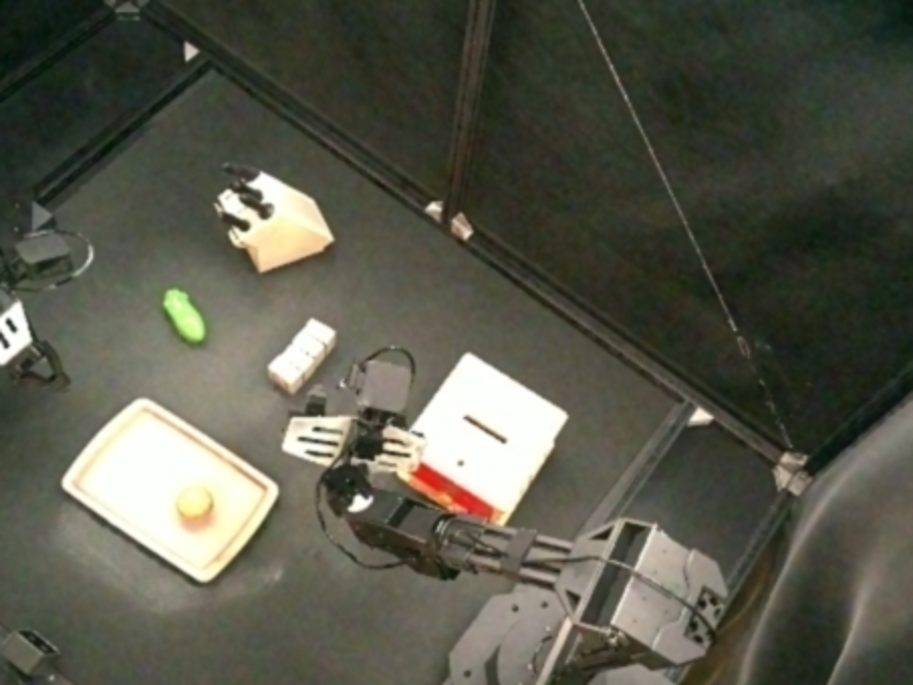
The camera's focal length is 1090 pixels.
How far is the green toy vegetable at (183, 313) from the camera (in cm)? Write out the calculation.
Actual size ≈ 7.6 cm
Opposite edges: (169, 291), (200, 340)
Apparent size = √((200 - 169)² + (340 - 291)²) = 58 px
Distance from the camera = focal length · actual size / apparent size = 1090 · 7.6 / 58 = 142.8 cm
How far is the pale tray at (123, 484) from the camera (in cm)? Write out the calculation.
Actual size ≈ 22.5 cm
Opposite edges: (95, 437), (249, 539)
Apparent size = √((249 - 95)² + (539 - 437)²) = 185 px
Distance from the camera = focal length · actual size / apparent size = 1090 · 22.5 / 185 = 132.6 cm
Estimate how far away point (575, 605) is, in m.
0.902
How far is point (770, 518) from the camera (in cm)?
141.6
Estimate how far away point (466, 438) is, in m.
1.291
